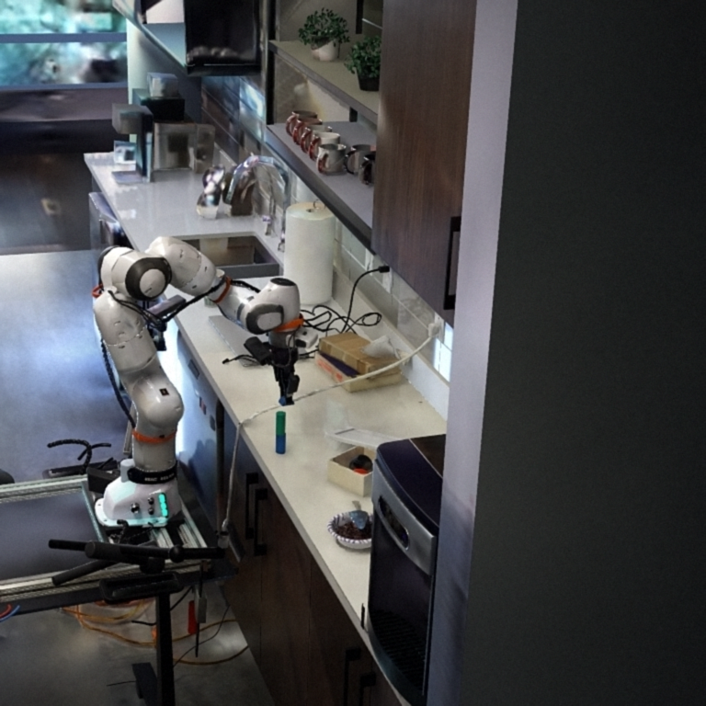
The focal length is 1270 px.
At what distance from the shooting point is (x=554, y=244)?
6.303 ft

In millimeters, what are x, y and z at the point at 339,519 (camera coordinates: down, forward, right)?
(418, 3187, -33)

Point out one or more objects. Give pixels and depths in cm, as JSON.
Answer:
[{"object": "countertop appliance", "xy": [401, 657], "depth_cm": 264.0}, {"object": "white tote lid", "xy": [341, 436], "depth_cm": 352.1}]

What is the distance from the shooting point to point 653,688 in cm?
236.1

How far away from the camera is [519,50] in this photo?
1.780 m

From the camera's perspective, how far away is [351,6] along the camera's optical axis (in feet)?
13.658

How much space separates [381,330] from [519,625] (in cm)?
213.9

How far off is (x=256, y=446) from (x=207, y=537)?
37.2 centimetres

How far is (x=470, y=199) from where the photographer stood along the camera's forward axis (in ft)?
6.452

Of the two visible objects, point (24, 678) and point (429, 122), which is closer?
point (429, 122)

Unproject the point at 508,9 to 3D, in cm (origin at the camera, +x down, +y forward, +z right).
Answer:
(-48.0, 177.9, 21.8)

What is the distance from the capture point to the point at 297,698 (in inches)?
136.89

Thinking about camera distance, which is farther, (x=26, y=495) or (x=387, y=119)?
(x=26, y=495)

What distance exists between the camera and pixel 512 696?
2.251m

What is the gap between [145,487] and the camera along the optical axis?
3251 mm

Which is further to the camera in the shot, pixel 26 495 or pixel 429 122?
pixel 26 495

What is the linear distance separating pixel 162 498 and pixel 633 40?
1.871m

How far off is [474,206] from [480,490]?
18.04 inches
